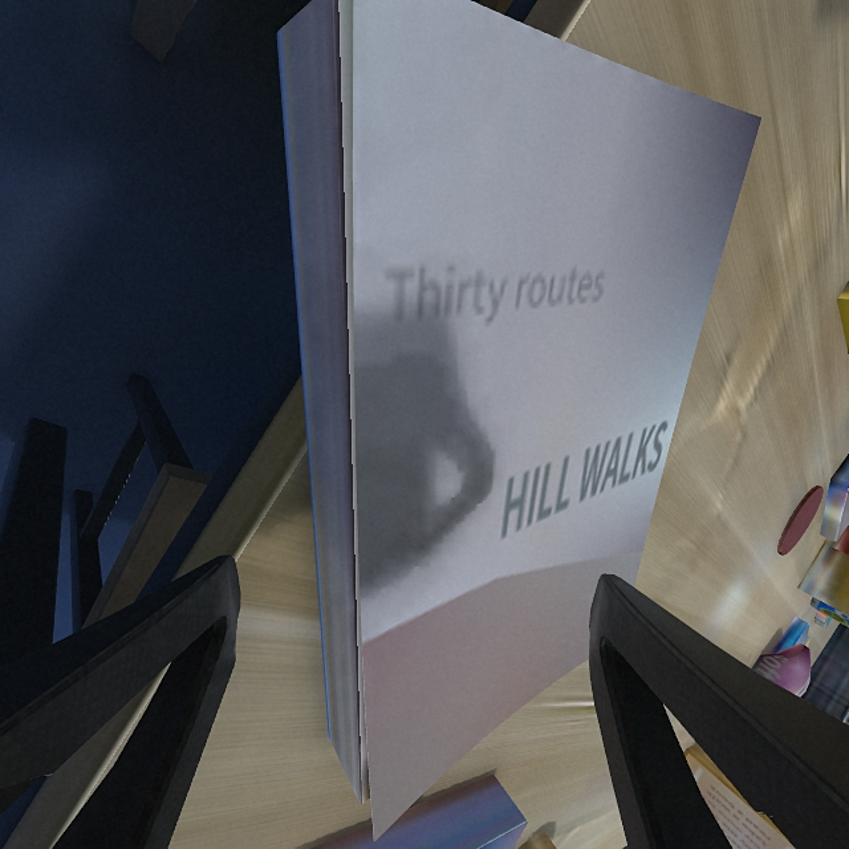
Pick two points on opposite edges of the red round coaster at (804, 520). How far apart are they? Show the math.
Physical size ≈ 8.9 cm
Edges: (779, 554), (821, 485)
Size in the image = √((821 − 779)² + (554 − 485)²) = 81 px
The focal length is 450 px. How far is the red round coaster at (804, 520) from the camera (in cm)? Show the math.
Distance = focal length × physical size / size in the image = 450 × 8.9 / 81 = 49.4 cm
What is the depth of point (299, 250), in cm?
10.3
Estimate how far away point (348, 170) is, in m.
0.08
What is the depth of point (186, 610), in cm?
7.6
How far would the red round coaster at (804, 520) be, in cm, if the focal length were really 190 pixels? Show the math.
Distance = focal length × physical size / size in the image = 190 × 8.9 / 81 = 20.9 cm
